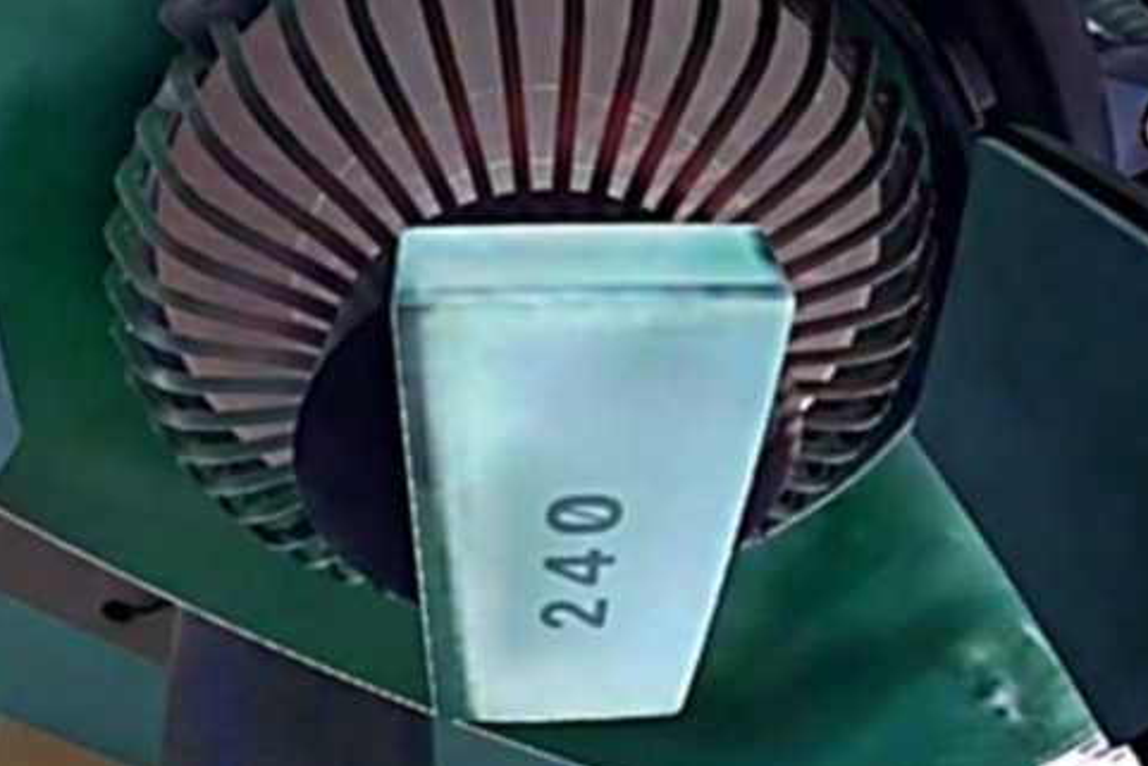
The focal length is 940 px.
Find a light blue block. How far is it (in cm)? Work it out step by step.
Pixel: (597, 483)
Edge pixels: (408, 472), (751, 472)
Size in the image = 751 − 408 = 343 px
Real size ≈ 4.2 cm
Distance from the camera = focal length × real size / size in the image = 940 × 4.2 / 343 = 11.5 cm
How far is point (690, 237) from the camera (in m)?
0.101
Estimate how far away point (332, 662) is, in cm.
28.5
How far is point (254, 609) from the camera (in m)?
0.265
